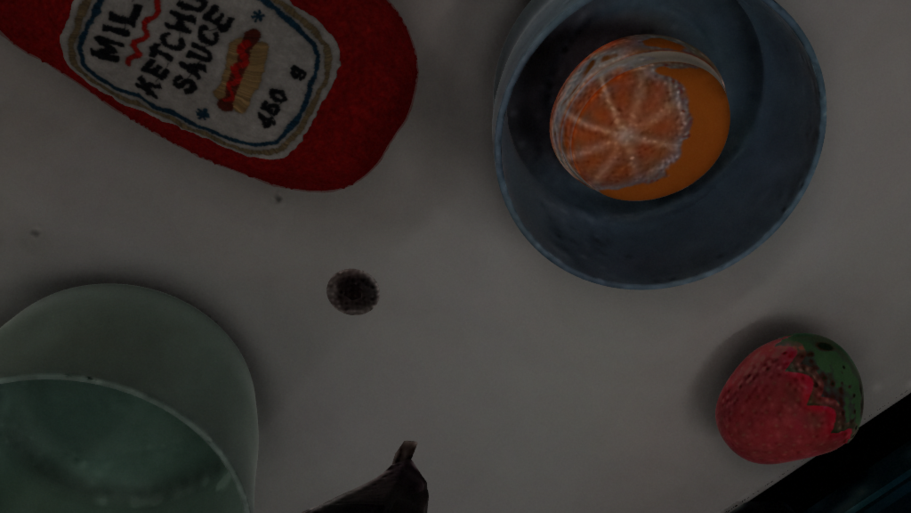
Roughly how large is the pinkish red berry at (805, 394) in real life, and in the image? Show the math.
Physical size ≈ 6.0 cm
Endpoints: (715, 414), (861, 382)
Size in the image = √((861 − 715)² + (414 − 382)²) = 149 px
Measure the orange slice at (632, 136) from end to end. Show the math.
Physical size ≈ 5.9 cm
Endpoints: (603, 194), (681, 40)
Size in the image = √((681 − 603)² + (194 − 40)²) = 173 px
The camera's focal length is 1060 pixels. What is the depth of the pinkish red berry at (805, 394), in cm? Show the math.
Depth = focal length × physical size ÷ size in the image = 1060 × 6.0 ÷ 149 = 42.7 cm
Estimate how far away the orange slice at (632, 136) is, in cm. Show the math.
Depth = focal length × physical size ÷ size in the image = 1060 × 5.9 ÷ 173 = 36.2 cm
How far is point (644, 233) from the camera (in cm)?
40.5
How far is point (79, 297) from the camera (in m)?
0.402
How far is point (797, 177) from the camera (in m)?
0.369
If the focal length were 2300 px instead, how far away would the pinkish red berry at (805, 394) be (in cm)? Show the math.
Depth = focal length × physical size ÷ size in the image = 2300 × 6.0 ÷ 149 = 92.6 cm
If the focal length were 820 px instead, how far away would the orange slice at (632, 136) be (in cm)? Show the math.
Depth = focal length × physical size ÷ size in the image = 820 × 5.9 ÷ 173 = 28.0 cm
